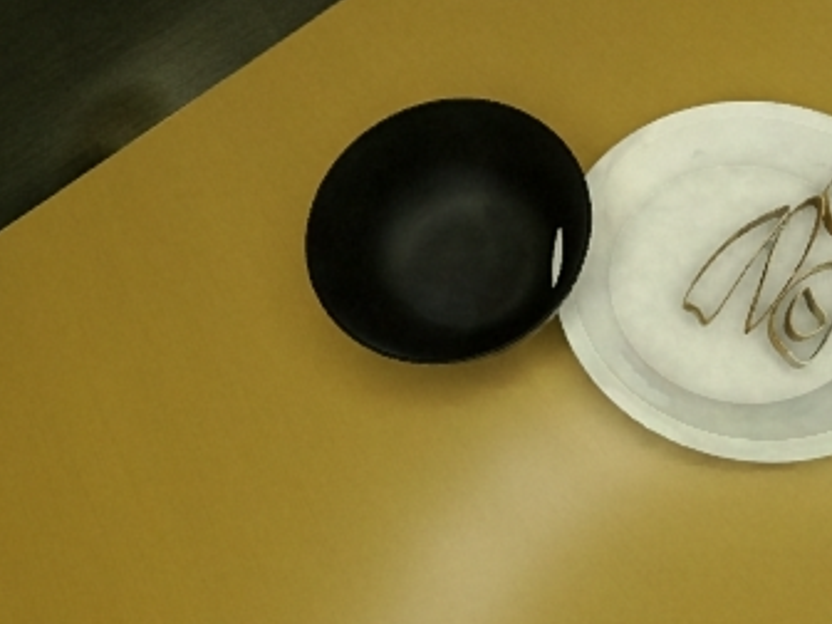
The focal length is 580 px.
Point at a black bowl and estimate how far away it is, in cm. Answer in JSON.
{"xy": [404, 286], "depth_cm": 40.0}
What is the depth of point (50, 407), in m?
0.423
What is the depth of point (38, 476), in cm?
40.6
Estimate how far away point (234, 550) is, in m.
0.366
